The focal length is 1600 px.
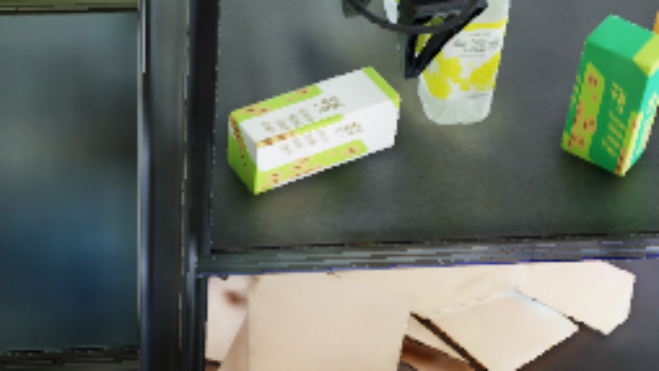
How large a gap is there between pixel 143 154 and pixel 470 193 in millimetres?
286

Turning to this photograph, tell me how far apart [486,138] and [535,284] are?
54.6cm

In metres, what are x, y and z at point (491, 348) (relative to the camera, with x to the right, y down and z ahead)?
(0.173, 0.175, 1.748)

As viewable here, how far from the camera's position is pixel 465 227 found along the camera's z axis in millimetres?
1223

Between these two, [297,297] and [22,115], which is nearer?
[22,115]

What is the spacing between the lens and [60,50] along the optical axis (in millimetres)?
1501

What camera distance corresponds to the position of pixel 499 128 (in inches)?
51.55

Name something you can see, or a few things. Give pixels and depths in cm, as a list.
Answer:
- cardboard scrap (299,343): 172.3 cm
- small carton (260,151): 119.9 cm

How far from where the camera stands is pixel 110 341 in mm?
1245

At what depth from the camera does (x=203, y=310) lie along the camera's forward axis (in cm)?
122.1

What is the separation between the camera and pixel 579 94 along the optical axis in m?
1.25

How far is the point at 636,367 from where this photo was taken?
69.16 inches

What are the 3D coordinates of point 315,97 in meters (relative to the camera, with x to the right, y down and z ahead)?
(-0.011, -0.068, 1.239)

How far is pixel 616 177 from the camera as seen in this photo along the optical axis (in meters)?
1.28

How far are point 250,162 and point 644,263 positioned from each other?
0.79 metres

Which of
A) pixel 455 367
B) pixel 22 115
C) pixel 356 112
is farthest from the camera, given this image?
pixel 455 367

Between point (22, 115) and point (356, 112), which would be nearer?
point (356, 112)

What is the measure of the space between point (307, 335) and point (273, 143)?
565 mm
